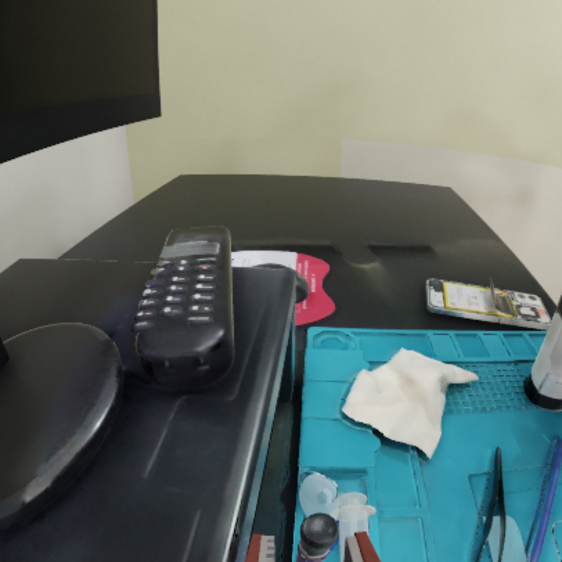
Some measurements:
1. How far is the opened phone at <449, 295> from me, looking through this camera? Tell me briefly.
Approximately 17.4 inches.
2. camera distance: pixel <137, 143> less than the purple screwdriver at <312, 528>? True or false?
False.
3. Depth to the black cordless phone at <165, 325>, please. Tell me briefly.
Close to 7.0 inches.
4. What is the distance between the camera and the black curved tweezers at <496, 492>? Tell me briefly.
About 8.0 inches.
